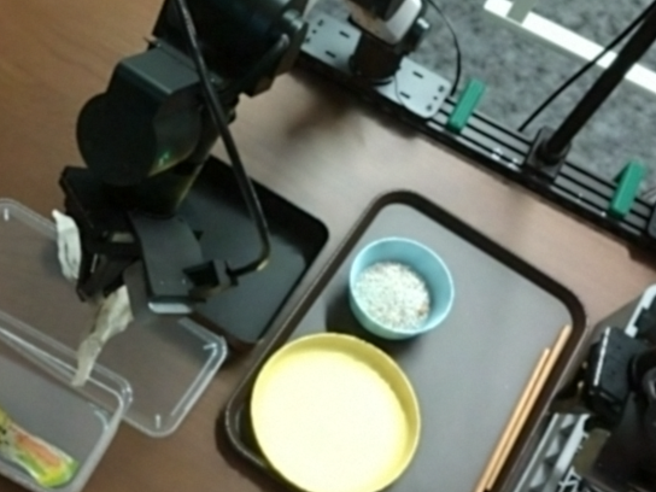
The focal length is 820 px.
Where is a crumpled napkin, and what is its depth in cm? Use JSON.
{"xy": [98, 329], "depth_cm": 70.3}
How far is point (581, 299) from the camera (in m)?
0.99
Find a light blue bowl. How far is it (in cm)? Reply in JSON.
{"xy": [437, 309], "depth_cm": 95.1}
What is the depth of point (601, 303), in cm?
101.1
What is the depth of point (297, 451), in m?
0.89
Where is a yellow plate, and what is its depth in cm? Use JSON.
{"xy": [340, 416], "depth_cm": 91.0}
